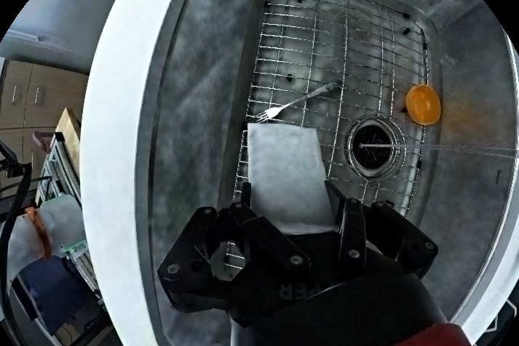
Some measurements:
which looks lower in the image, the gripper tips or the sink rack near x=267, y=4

In the image, the gripper tips appear lower than the sink rack near x=267, y=4.

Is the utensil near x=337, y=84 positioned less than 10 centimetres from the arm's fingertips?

no

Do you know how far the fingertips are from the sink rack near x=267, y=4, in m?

0.372 metres from the fingertips.

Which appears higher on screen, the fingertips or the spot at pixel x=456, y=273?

In the picture, the fingertips appear higher than the spot at pixel x=456, y=273.

